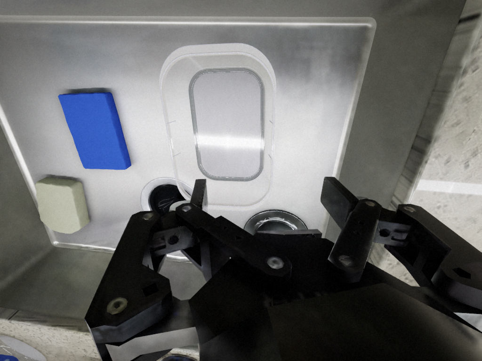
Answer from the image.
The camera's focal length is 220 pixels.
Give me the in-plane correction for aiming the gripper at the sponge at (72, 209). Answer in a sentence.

The lateral and vertical move bringing the gripper in line with the sponge at (72, 209) is 0.299 metres left and 0.135 metres down.

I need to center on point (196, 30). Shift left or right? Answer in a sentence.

Point (196, 30) lies to the gripper's left.

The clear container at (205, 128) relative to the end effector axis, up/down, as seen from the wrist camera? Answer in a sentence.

Relative to where the jaws point in the wrist view, the clear container at (205, 128) is 0.009 metres up.

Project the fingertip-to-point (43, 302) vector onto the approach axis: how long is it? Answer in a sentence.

Along the tool axis, point (43, 302) sits beyond the tool tip by 0.097 metres.

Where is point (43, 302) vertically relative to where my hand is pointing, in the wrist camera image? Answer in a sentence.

The gripper-frame vertical offset from the gripper line to point (43, 302) comes out to 0.244 metres down.

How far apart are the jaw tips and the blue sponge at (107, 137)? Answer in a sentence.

The distance from the fingertips to the blue sponge at (107, 137) is 0.271 metres.

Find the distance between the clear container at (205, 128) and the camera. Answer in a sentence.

The distance between the lens and the clear container at (205, 128) is 0.317 metres.

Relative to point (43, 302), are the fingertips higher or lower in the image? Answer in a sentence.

The fingertips are higher in the image.

